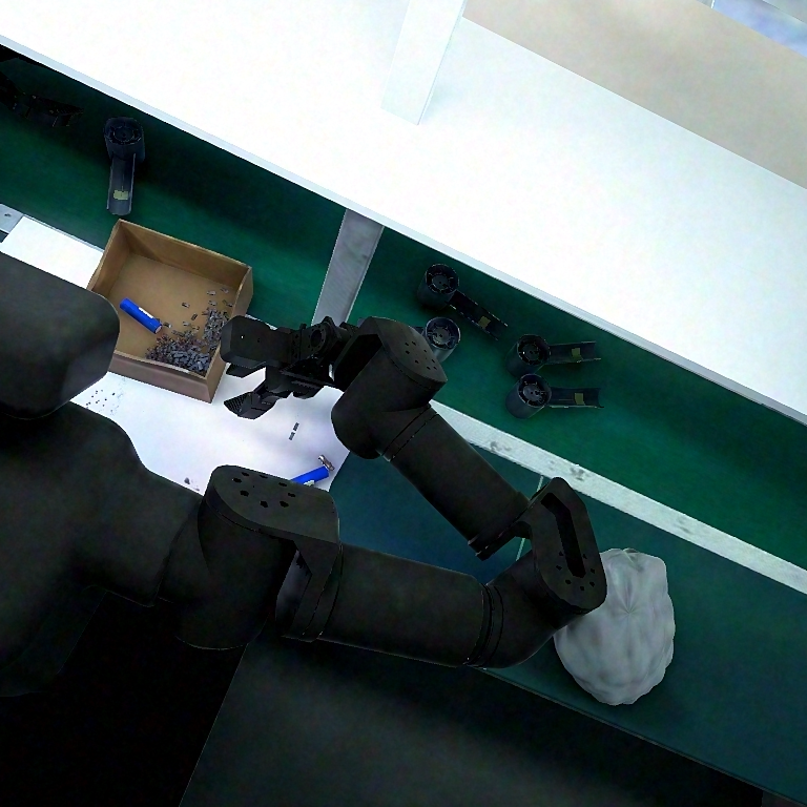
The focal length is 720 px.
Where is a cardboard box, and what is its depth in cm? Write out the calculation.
Pixel: (141, 264)
Opposite edges: (138, 381), (187, 241)
Apparent span = sqrt((187 - 138)**2 + (381 - 241)**2) = 148 px
True span ~ 22.7 cm
Distance = focal length * true span / apparent span = 720 * 22.7 / 148 = 110.4 cm
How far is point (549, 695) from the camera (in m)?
1.082
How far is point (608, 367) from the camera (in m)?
1.330
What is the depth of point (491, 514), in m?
0.726
